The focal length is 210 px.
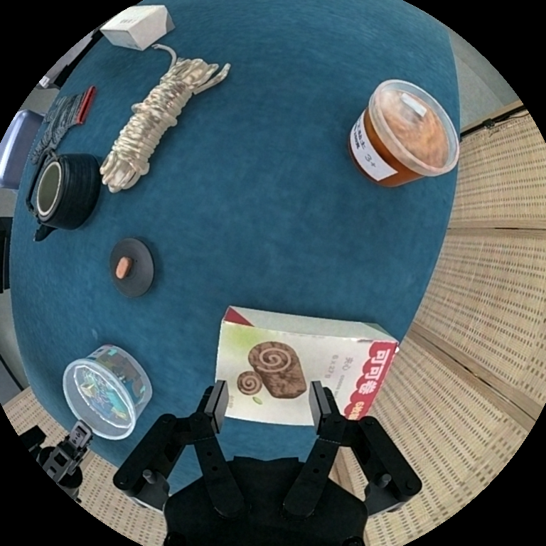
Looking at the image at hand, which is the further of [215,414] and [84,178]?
[84,178]

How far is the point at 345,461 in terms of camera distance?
400mm

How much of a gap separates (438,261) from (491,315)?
0.39m

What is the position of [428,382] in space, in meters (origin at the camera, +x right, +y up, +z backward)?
(0.468, -0.329, -0.444)

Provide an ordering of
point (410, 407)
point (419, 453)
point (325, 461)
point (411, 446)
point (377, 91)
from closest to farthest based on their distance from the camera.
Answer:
point (325, 461) < point (377, 91) < point (419, 453) < point (411, 446) < point (410, 407)

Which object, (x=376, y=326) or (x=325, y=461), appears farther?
(x=376, y=326)

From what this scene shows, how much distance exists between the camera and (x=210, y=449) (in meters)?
0.07

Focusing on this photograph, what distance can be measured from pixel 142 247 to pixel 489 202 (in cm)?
102.2

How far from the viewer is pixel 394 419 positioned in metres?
0.42

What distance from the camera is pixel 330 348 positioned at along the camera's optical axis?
150mm

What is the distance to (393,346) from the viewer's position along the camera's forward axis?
0.15 metres

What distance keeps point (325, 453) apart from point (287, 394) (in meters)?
0.09

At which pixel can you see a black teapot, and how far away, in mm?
(65,178), 114 mm

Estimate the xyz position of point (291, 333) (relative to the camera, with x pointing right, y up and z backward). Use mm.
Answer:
(13, -44, -148)

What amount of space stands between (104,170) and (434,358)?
0.85m

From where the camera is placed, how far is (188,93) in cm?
13.9

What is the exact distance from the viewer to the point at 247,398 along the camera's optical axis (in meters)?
0.16

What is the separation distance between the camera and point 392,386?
539 millimetres
